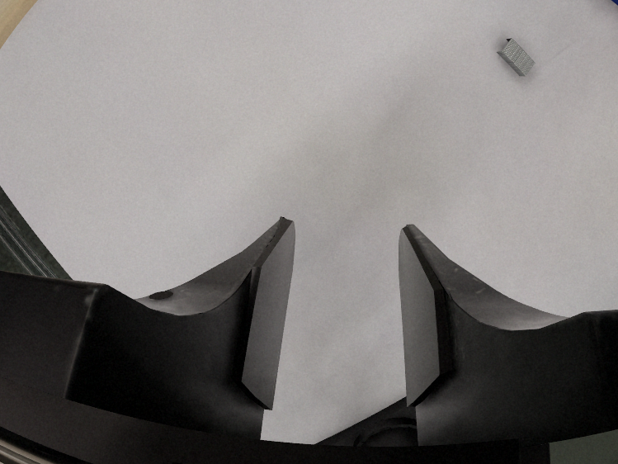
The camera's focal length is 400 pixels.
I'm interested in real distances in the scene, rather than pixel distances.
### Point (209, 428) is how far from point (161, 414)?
about 2.3 centimeters

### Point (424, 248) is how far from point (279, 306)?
about 4.8 centimeters

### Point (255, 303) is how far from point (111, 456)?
about 6.4 centimeters

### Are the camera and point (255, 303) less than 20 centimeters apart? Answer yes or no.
yes

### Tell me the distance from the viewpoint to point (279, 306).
about 12.5 centimeters

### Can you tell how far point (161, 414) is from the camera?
about 4.8 centimeters

